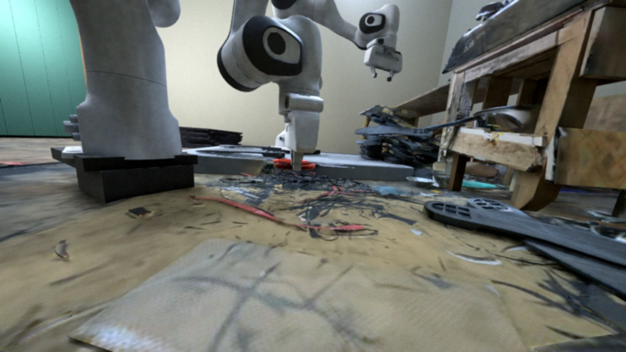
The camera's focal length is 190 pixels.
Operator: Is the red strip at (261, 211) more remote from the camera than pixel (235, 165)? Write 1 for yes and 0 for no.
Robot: 0
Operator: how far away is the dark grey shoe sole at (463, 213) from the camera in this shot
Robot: 0.319m
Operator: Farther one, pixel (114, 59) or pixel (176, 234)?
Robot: pixel (114, 59)
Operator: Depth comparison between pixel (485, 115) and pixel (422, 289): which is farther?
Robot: pixel (485, 115)
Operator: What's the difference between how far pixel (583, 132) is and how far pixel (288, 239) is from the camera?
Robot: 0.110m
